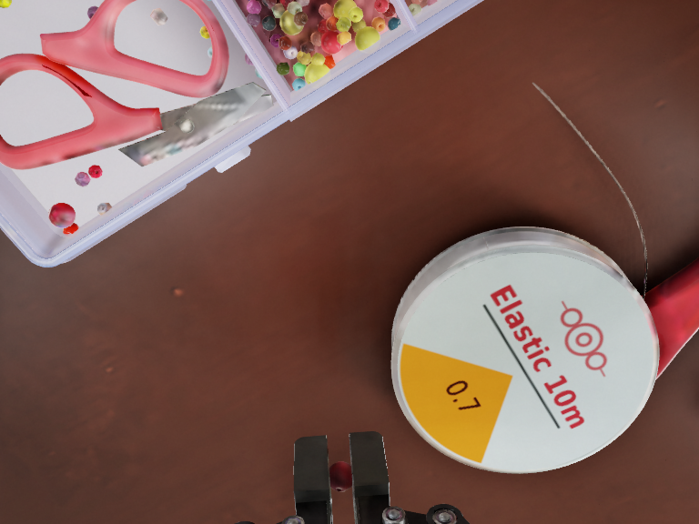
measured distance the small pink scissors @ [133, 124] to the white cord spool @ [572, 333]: 116 millimeters
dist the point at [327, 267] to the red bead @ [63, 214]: 66 millimeters
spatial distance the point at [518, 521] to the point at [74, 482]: 138 millimeters
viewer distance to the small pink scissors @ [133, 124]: 158 millimeters
